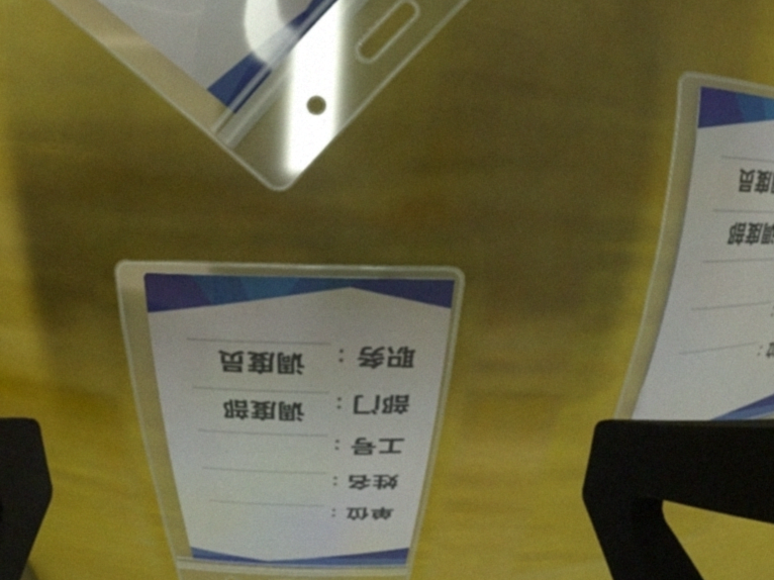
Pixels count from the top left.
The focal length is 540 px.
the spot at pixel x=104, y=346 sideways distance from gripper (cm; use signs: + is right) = -5
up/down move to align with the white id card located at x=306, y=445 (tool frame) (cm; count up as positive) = -2
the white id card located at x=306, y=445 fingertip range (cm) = 5
